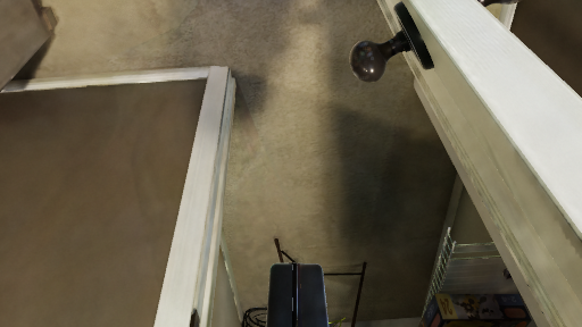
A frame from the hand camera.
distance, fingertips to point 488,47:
19.0 cm
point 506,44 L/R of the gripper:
right
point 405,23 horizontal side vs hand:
right
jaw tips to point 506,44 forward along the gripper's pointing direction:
14.9 cm
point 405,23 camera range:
37.4 cm
